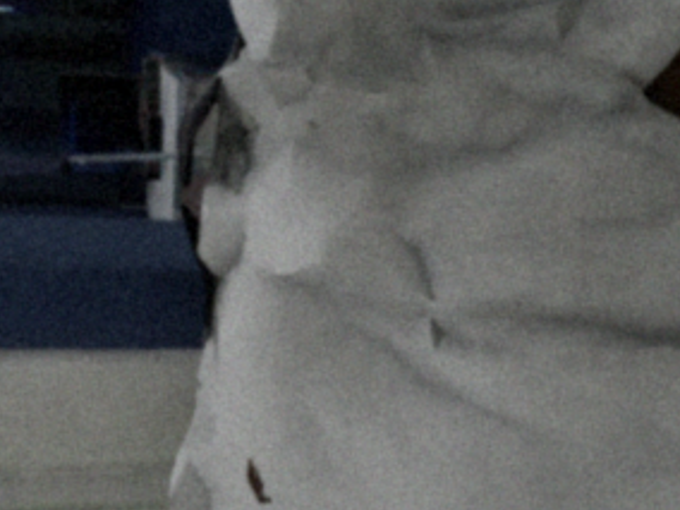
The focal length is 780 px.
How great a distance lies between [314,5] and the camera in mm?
347

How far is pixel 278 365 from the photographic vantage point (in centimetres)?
37.4

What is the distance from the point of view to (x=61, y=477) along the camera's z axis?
20.75 inches

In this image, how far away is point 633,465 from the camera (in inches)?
13.69

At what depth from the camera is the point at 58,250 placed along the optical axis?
0.509 meters

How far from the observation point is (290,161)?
1.164 ft

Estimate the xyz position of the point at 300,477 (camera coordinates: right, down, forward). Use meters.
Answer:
(-0.020, 0.110, 0.373)

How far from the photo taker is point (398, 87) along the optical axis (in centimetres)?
35.1

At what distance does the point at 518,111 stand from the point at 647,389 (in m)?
0.132

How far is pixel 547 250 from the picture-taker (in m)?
0.339

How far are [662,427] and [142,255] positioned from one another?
330 millimetres

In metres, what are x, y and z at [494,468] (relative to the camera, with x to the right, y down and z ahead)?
(0.068, 0.097, 0.355)

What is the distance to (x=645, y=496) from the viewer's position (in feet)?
1.118

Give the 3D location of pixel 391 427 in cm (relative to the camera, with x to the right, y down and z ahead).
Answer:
(2.3, 8.2, 36.7)
